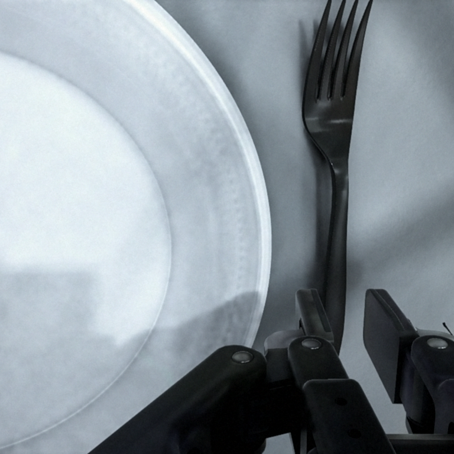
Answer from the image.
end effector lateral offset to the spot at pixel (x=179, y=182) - left 5.9 cm
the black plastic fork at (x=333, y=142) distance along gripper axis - 6.4 cm
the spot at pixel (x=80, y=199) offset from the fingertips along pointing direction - 2.0 cm
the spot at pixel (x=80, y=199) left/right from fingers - left 9.6 cm
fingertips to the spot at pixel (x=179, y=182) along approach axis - 2.8 cm
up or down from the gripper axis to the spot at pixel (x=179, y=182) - up
